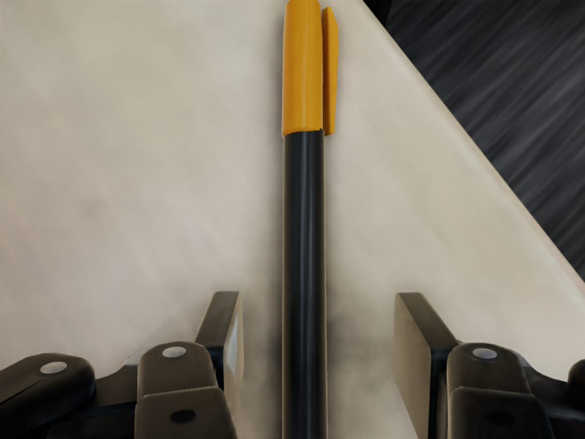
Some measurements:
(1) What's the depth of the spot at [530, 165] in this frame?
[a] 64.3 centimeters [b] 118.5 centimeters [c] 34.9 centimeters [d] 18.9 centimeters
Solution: [b]
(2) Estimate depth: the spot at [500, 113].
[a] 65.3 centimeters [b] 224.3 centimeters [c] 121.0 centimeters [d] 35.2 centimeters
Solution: [c]
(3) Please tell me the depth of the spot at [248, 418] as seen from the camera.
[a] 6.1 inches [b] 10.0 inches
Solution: [a]
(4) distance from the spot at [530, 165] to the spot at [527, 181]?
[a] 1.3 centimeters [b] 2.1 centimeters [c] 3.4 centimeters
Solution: [c]
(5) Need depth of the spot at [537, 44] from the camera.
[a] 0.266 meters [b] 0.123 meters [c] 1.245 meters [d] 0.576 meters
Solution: [c]
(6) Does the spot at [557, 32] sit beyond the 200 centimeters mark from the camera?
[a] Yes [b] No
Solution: [b]
